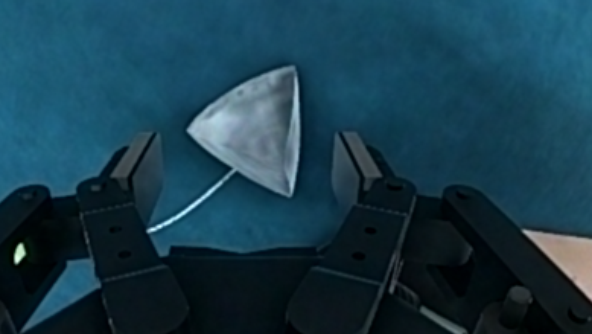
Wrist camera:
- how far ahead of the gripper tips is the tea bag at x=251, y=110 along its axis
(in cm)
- 1.6 cm
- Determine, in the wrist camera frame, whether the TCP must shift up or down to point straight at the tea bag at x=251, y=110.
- up
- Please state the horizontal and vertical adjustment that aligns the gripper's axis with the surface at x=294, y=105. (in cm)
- right: 1.7 cm, up: 1.6 cm
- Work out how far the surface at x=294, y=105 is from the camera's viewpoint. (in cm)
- 16.1 cm
